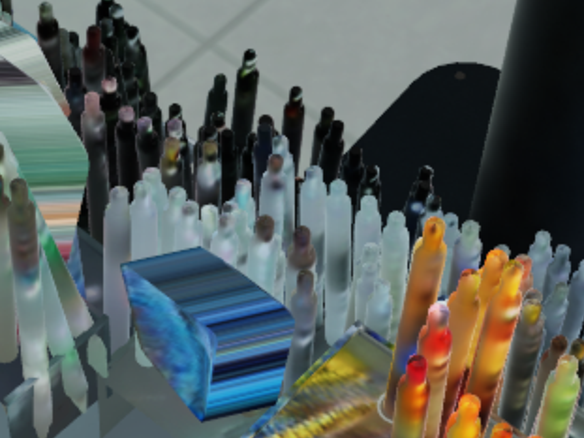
Question: How much farther from the camera is the spot at pixel (507, 91) than the spot at pixel (46, 320) (millimetres)?
Answer: About 919 mm further away.

Question: In terms of depth, which comes first from the camera: the spot at pixel (254, 83) or the spot at pixel (53, 346)?
Answer: The spot at pixel (53, 346) is the nearer one.

Question: Work out how far the spot at pixel (27, 85) is from the spot at pixel (254, 83). Give it in millimetres.
Answer: 228 mm

Question: What depth would a depth sensor at the camera report for the spot at pixel (27, 85) (millimetres)?
Answer: 648 mm.

Question: In the actual world, the spot at pixel (53, 346) is how far from the spot at pixel (372, 406) (millimetres)?
Answer: That's roughly 129 mm.

Question: I want to know how far the spot at pixel (46, 320) is from the spot at pixel (507, 91). Give it in millimetres.
Answer: My estimate is 968 mm.

Question: i need the depth for the spot at pixel (53, 166)
Give it in millimetres.
Answer: It's 661 mm away.

